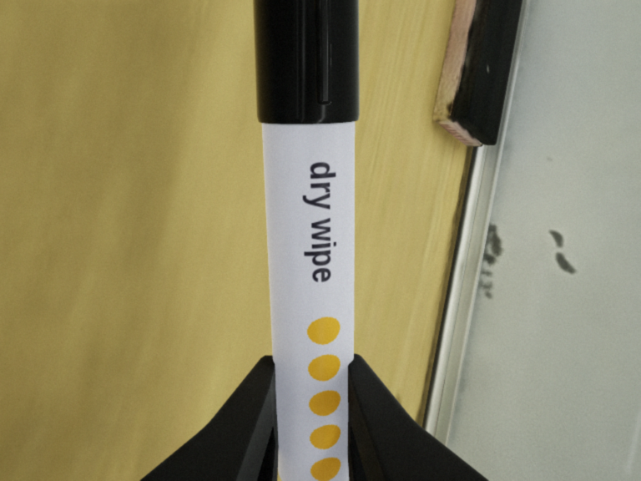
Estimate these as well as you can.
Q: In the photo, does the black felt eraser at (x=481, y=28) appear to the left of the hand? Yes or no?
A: No.
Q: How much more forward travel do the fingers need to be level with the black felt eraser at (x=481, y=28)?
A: Around 20 centimeters.
